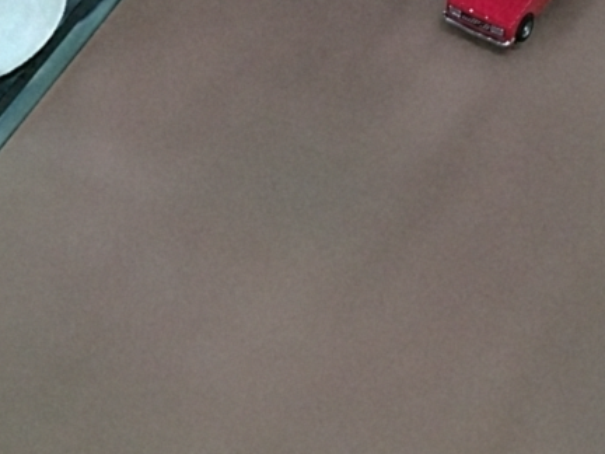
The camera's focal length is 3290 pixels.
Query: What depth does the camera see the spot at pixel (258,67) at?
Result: The spot at pixel (258,67) lies at roughly 186 centimeters from the camera.
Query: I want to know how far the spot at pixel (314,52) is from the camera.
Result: From the lens, the spot at pixel (314,52) is about 186 centimeters away.
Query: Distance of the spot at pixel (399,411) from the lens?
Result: By my estimate, the spot at pixel (399,411) is 170 centimeters from the camera.
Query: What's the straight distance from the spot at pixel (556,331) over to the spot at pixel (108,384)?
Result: The vector from the spot at pixel (556,331) to the spot at pixel (108,384) has a length of 24 centimeters.
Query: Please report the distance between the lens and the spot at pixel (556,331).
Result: The z-distance from the camera to the spot at pixel (556,331) is 172 centimeters.
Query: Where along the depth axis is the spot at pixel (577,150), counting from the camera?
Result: From the viewpoint of this photo, the spot at pixel (577,150) is 180 centimeters away.
